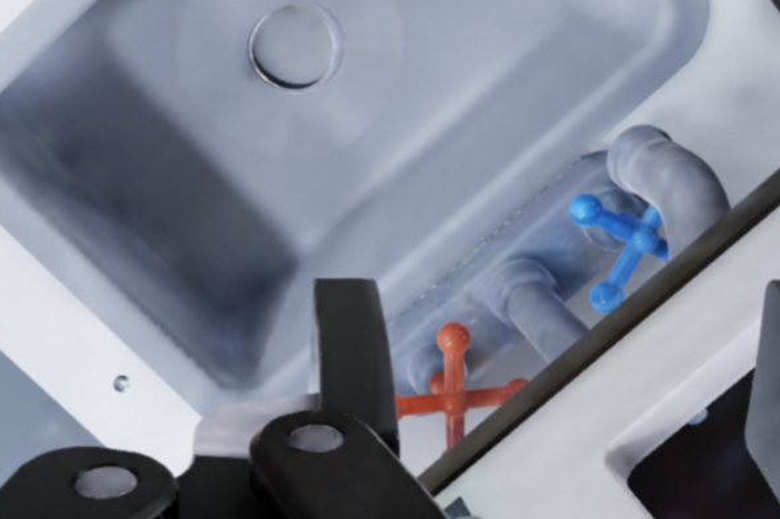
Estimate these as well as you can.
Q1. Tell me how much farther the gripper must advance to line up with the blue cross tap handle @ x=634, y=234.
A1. 34.6 cm.

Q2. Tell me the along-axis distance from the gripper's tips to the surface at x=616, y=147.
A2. 30.0 cm.

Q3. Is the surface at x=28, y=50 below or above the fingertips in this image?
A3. Above.

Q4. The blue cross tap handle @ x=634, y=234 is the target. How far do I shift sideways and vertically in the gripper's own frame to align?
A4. 10.1 cm to the right, 10.8 cm down.

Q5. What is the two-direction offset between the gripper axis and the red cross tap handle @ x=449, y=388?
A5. 3.7 cm to the right, 16.5 cm down.

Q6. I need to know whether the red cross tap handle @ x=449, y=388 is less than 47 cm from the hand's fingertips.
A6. Yes.

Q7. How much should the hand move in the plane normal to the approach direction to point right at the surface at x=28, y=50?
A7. 11.8 cm to the left, 5.1 cm down.

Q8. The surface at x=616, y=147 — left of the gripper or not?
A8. No.

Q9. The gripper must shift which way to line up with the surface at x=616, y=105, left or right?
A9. Right.

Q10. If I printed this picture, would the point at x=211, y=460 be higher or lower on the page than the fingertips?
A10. Lower.

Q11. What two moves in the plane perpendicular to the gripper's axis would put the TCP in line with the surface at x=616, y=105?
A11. 10.4 cm to the right, 7.8 cm down.

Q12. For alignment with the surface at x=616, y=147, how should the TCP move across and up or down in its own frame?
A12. 7.9 cm to the right, 6.3 cm down.

